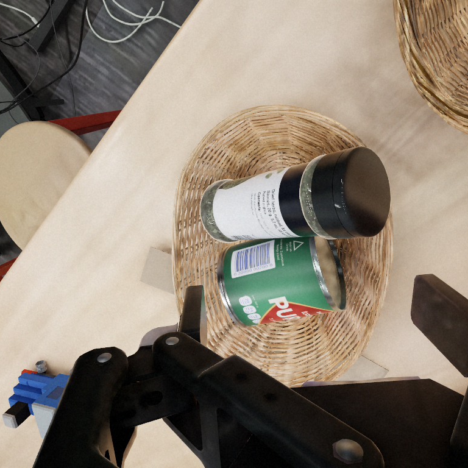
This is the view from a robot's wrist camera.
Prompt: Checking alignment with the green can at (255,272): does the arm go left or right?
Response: left

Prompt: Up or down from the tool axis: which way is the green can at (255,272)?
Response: down

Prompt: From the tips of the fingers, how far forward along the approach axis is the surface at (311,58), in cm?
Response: 14 cm

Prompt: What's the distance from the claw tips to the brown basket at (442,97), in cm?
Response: 12 cm

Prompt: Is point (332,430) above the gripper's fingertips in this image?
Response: no

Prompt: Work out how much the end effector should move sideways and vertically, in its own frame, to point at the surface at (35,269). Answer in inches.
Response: 10 in to the left, 4 in down

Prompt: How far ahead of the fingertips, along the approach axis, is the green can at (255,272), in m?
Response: 0.09 m

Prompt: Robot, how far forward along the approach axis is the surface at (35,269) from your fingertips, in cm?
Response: 26 cm

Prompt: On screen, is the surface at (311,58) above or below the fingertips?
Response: above

